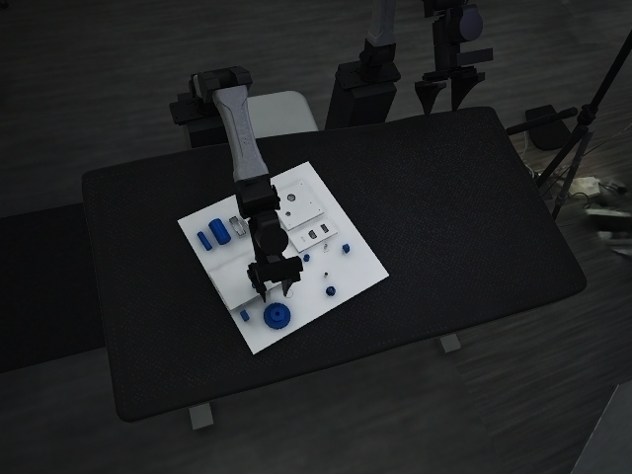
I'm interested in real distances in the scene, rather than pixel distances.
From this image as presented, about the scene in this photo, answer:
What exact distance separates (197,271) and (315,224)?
1.027ft

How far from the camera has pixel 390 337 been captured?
3.791ft

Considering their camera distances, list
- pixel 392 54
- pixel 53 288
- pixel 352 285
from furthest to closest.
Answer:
pixel 53 288 → pixel 392 54 → pixel 352 285

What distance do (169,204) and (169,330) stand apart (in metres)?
0.323

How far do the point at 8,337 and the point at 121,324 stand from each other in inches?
37.39

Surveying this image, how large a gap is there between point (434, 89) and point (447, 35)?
0.369 feet

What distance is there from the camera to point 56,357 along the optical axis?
1742 mm

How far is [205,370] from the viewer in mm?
1072

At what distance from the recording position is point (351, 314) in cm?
117.0

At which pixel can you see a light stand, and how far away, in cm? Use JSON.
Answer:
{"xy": [587, 129], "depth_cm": 139.0}

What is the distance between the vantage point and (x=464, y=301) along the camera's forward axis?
1.222 m

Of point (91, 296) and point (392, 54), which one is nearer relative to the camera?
point (392, 54)

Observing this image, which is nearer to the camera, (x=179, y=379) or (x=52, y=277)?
(x=179, y=379)

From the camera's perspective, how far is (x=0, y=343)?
1740mm

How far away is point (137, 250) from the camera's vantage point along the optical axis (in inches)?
46.23

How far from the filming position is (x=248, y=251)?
3.945 feet

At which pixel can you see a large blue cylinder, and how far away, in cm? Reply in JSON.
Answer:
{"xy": [217, 227], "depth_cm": 118.4}

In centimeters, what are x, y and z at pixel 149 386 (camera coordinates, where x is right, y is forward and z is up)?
(-35.3, 104.4, -31.7)

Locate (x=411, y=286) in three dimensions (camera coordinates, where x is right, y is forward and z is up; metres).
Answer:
(0.237, 1.222, -0.124)
